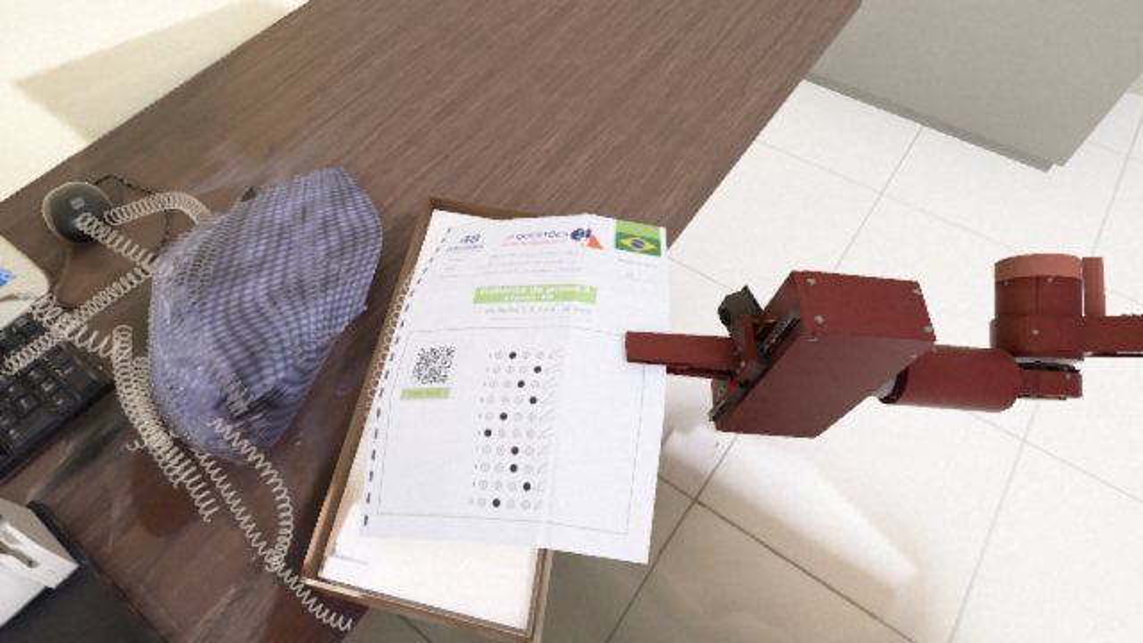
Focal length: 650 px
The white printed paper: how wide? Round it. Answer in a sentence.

Side to side, the width of the white printed paper is about 21 cm.

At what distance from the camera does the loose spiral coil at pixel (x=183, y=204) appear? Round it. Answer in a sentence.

Seen from the camera, the loose spiral coil at pixel (x=183, y=204) lies at a depth of 58 cm.

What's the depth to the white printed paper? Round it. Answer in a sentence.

Looking through the camera, the white printed paper is about 42 cm away.

